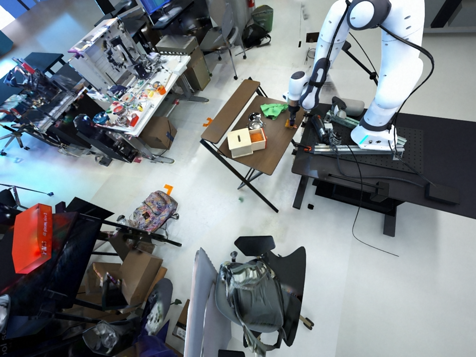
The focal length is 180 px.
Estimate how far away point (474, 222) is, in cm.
141.8
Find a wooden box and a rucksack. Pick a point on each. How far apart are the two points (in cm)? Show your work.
Wooden box: pixel (240, 142), depth ≈ 118.4 cm
Rucksack: pixel (254, 304), depth ≈ 82.5 cm
Difference in the image plane ≈ 81.8 cm
Depth difference = 118.4 - 82.5 = 35.9 cm
Distance = √(difference in the image plane² + depth difference²) = √(81.8² + 35.9²) = 89.3 cm
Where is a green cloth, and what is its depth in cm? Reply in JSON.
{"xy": [274, 109], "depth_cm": 133.9}
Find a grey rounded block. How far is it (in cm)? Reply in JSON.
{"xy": [357, 105], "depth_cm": 113.3}
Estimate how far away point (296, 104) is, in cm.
107.1
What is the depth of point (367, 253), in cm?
147.2
